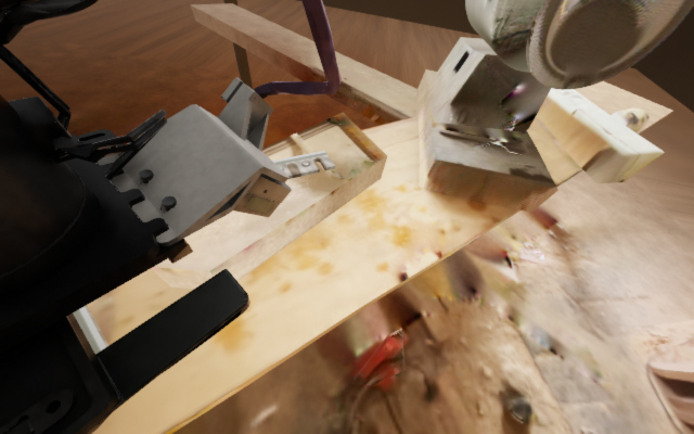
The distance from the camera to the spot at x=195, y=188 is 10.7 centimeters.
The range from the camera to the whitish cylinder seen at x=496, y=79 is 27.9 centimeters.
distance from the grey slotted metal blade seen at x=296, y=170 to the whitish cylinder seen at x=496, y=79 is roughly 25.4 centimeters
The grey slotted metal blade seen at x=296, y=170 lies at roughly 24.3 centimeters from the camera.
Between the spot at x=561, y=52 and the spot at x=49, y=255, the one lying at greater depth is the spot at x=561, y=52.
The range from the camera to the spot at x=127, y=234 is 9.2 centimeters.
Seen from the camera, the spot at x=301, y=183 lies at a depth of 24.0 centimeters.
